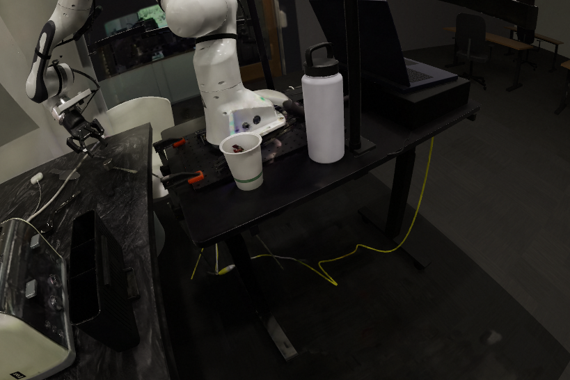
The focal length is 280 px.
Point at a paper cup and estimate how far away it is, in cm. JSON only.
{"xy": [248, 162], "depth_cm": 57.3}
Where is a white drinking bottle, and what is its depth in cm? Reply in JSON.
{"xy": [321, 113], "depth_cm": 59.5}
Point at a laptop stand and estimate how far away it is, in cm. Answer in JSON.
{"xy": [399, 113], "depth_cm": 76.2}
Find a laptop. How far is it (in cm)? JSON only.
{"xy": [378, 68], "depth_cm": 82.2}
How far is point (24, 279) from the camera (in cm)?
27.9
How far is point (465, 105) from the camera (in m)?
0.867
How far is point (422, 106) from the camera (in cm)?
72.4
